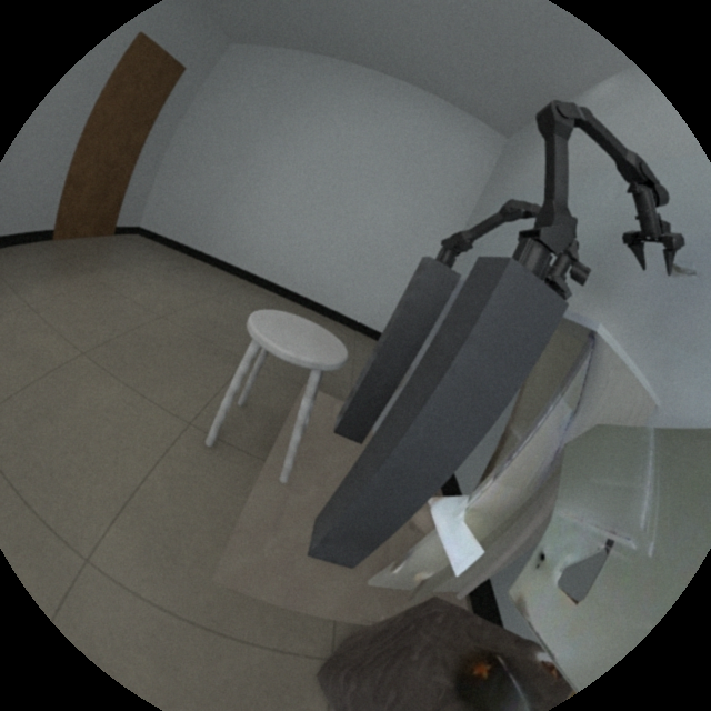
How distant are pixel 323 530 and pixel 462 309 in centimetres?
61.3

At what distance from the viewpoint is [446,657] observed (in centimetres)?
20.1

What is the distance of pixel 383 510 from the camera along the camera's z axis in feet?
1.751

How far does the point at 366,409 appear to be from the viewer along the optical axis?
1.156 m

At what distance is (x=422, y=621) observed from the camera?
27.4 centimetres

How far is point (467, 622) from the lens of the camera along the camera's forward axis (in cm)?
25.9

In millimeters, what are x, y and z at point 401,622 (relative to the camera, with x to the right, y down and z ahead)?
(79, 455, 314)

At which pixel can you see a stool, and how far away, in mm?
(274,339), 688 mm

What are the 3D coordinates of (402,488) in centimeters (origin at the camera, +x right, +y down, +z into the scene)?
(9.4, 26.4, 50.7)

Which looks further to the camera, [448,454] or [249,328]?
[249,328]

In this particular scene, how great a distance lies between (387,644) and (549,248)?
70.9 centimetres

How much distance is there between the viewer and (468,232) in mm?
912

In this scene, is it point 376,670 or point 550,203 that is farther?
point 550,203

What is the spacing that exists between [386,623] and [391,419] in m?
0.433

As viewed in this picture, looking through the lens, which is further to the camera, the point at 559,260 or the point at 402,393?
the point at 559,260

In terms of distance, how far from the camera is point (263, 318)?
77.9 centimetres

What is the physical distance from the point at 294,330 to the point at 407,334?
0.439 meters

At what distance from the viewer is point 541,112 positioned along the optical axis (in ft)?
1.006
